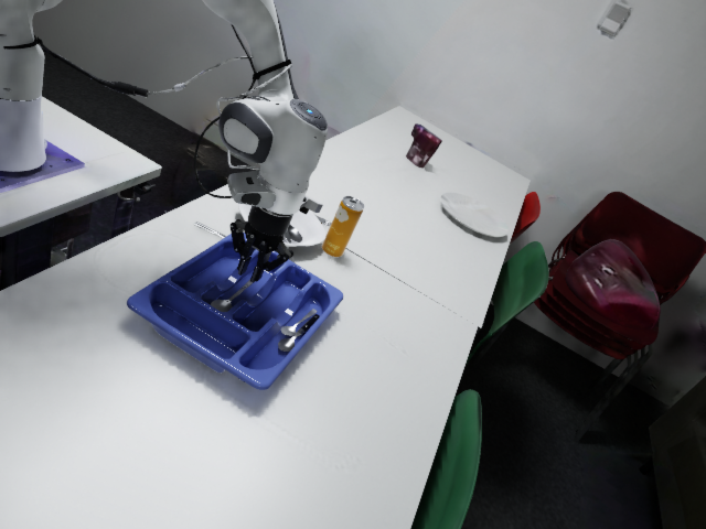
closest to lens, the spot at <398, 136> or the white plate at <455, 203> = the white plate at <455, 203>
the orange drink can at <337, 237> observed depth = 126 cm
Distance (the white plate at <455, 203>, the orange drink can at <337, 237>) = 74 cm
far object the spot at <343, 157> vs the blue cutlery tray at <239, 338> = the spot at <343, 157>
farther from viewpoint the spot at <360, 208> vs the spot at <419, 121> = the spot at <419, 121>
